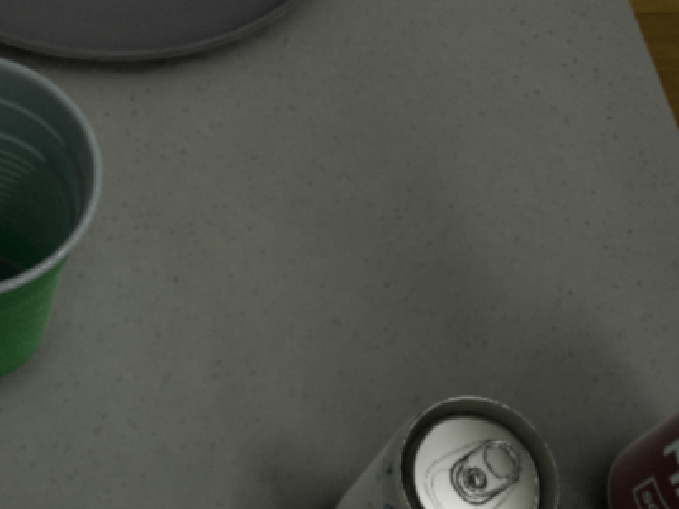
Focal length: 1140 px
Q1. Could you check which is nearer to the camera, point column 199, row 453 or point column 245, row 119?
A1. Point column 199, row 453

Q2. What is the distance between the camera and point column 71, row 32? A rough figure will do.
A2. Approximately 52 cm

Q3. camera to point column 240, row 415 distance pls
A rough figure will do.
A3. Approximately 46 cm

Q4. What depth does the camera see point column 14, row 57 at? A rough figure will do.
A4. Approximately 52 cm

Q5. Range to point column 643, row 258? A rough figure will do.
A5. Approximately 55 cm

